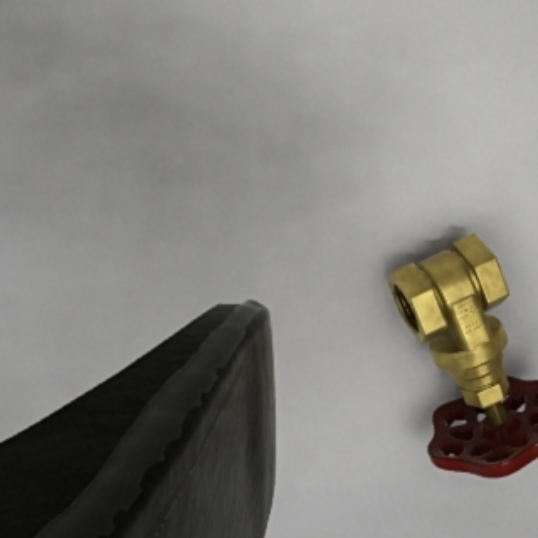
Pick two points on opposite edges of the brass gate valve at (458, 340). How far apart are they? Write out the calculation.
True size: about 7.0 cm
Opposite edges: (421, 262), (519, 469)
Size in the image = sqrt((519 - 421)^2 + (469 - 262)^2) = 229 px
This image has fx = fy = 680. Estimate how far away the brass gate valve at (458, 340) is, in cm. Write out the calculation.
Depth = focal length * true size / size in the image = 680 * 7.0 / 229 = 20.8 cm
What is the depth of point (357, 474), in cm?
25.1
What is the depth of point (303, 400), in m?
0.233
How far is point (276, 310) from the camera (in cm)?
21.8
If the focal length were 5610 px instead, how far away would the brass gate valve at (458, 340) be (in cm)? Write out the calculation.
Depth = focal length * true size / size in the image = 5610 * 7.0 / 229 = 171.5 cm
